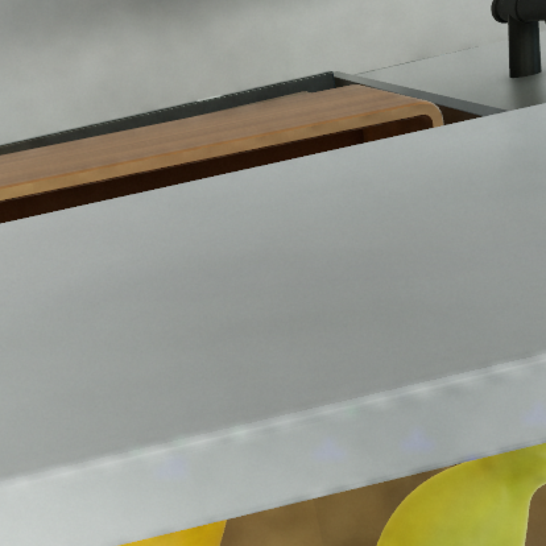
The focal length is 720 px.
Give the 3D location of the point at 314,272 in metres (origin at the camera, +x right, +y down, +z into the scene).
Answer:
(0.007, 0.001, 0.122)

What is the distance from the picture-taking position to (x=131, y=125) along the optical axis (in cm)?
57.3

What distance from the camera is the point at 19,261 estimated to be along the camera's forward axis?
0.17 metres

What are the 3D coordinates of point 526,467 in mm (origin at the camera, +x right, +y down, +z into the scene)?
(45, 34, 123)

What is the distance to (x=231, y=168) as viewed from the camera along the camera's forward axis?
0.42m

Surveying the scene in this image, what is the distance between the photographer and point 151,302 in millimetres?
123

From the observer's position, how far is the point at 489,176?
157 millimetres

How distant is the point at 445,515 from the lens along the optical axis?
0.413 ft

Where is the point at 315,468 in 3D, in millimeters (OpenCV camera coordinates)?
(5, 23, 81)

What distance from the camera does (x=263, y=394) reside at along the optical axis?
8.4 centimetres

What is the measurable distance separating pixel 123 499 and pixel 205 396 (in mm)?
16

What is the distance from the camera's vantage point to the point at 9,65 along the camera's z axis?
590mm

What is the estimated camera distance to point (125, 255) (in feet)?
0.51
